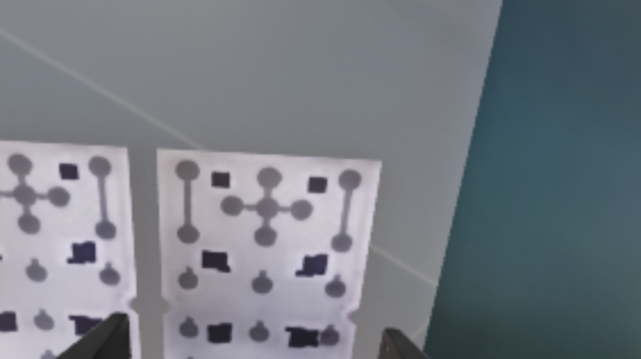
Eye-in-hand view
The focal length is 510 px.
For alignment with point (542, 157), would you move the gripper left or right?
Right.
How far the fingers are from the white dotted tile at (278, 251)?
Approximately 0.020 meters.
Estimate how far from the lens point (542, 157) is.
Approximately 0.104 meters.
